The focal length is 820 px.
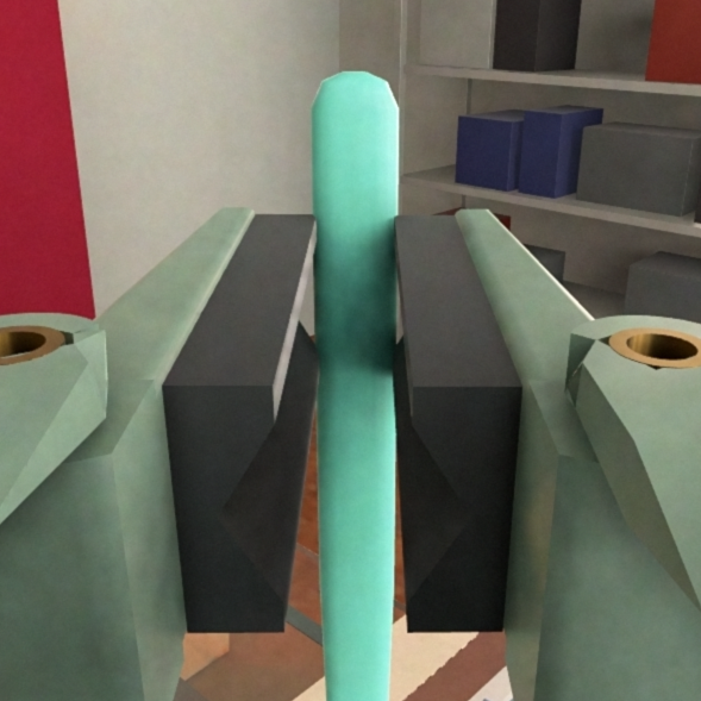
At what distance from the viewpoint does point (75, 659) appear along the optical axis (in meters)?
0.050

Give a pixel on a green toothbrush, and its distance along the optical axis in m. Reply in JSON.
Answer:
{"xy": [362, 618], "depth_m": 0.123}

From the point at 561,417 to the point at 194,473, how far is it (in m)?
0.026

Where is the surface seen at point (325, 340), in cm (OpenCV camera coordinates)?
(-0.3, -0.1, 10.6)

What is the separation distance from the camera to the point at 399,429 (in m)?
0.088

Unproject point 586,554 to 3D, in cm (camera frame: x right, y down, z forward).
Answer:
(1.3, 1.2, 4.6)

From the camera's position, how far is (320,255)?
102mm

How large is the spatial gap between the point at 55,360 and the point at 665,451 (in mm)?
32

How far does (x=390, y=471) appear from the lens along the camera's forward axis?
11.4cm

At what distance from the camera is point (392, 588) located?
0.402 ft

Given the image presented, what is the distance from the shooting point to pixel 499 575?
0.062 meters

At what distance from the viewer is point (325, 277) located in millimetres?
103

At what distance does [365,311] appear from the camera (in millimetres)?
104
